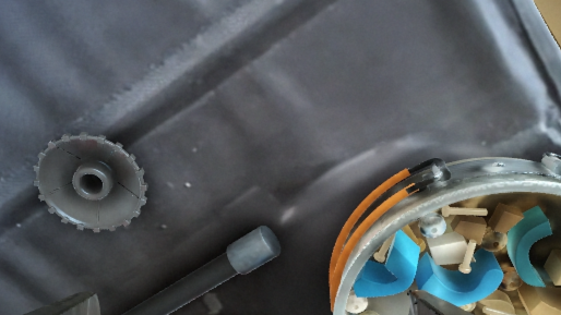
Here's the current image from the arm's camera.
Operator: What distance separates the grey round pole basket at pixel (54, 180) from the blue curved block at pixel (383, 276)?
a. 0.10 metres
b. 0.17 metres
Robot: b
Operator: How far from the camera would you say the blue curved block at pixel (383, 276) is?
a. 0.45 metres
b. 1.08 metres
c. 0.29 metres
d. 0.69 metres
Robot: c
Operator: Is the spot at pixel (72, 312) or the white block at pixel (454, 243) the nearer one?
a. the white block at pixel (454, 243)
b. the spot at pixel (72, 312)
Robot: b
